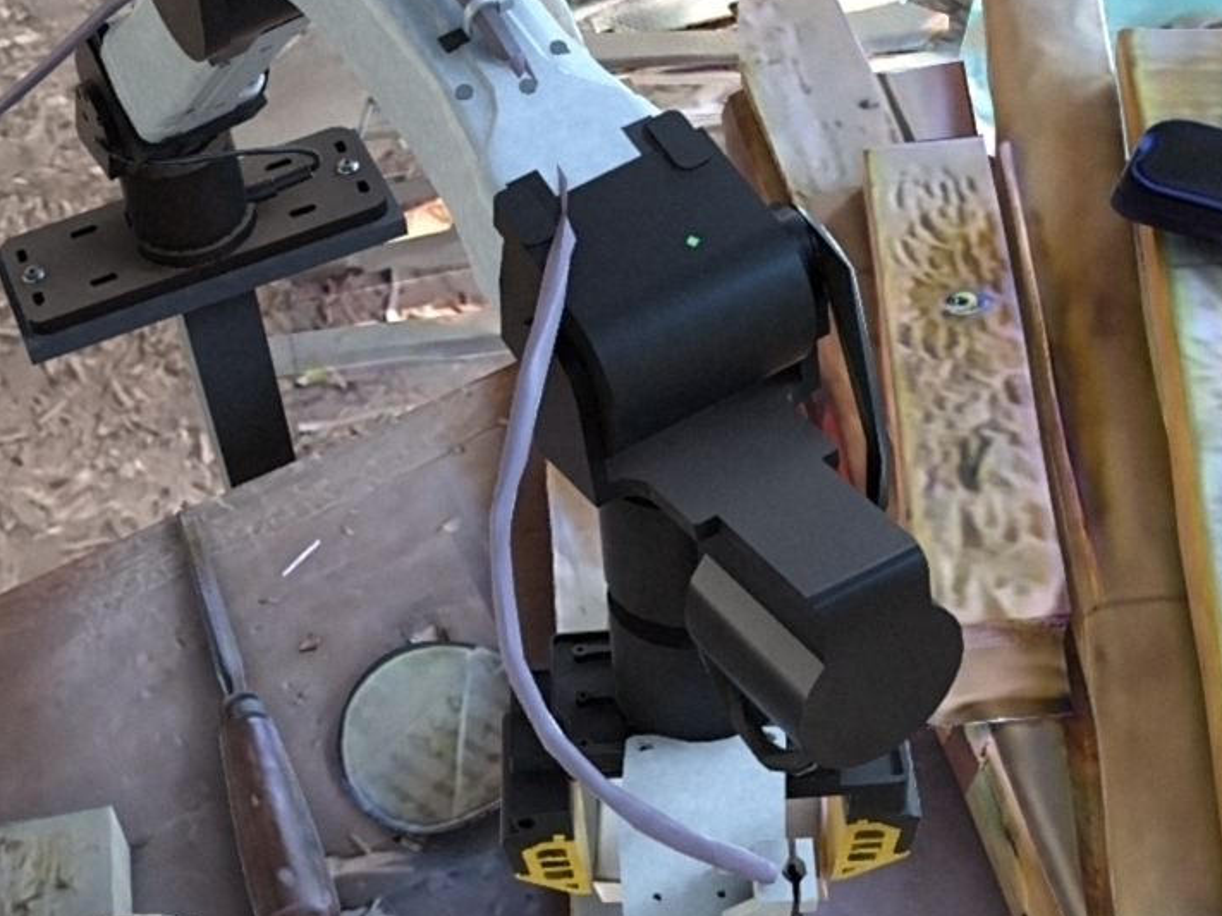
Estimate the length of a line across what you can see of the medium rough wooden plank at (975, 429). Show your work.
Actual span ≈ 6.0 cm
Edge pixels: (892, 439), (1037, 422)
Span in the image = √((1037 - 892)² + (439 - 422)²) = 146 px
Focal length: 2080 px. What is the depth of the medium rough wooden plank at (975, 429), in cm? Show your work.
Distance from the camera = focal length · actual span / span in the image = 2080 · 6.0 / 146 = 85.5 cm
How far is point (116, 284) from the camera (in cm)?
107.5
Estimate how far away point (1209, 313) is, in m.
0.860
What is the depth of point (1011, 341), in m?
0.907
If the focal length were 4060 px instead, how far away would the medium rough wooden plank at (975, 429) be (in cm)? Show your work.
Distance from the camera = focal length · actual span / span in the image = 4060 · 6.0 / 146 = 166.8 cm
